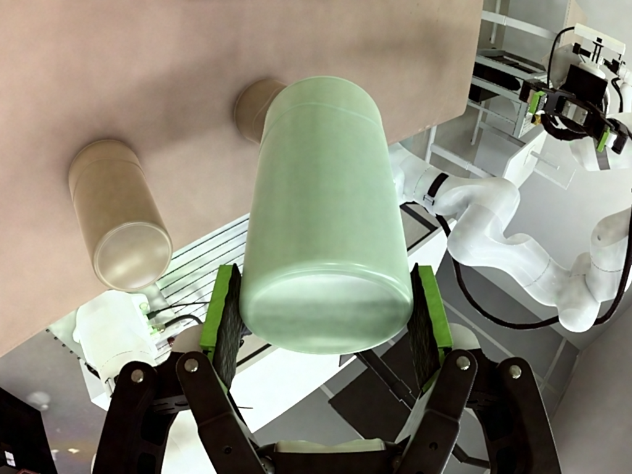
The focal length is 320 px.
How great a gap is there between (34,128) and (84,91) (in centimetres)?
6.5

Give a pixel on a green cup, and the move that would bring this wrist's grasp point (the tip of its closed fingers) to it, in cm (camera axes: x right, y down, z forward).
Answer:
(345, 299), offset (0.6, 0.8, -2.6)

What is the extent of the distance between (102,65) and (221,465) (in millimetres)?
343

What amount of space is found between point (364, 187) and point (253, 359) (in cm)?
81.6

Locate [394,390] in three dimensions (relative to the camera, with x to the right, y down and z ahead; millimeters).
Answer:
(147, 290, 537)

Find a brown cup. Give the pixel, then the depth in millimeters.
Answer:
(103, 216), 195 millimeters

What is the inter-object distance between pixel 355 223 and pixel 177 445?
426 mm

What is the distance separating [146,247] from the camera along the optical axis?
21.5 centimetres

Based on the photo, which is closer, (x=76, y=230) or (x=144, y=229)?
(x=144, y=229)

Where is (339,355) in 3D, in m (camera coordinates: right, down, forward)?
(0.100, 0.501, 1.271)

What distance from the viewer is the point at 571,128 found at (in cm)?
31.7

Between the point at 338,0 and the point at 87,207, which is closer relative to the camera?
the point at 87,207

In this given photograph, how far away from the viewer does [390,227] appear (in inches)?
4.56

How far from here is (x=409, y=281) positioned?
4.34 inches

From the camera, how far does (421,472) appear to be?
0.062m

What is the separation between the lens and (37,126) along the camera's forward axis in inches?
8.51

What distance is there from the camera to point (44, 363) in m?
1.189

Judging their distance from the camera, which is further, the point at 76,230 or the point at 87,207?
the point at 76,230

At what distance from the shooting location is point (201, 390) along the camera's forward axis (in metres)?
0.082
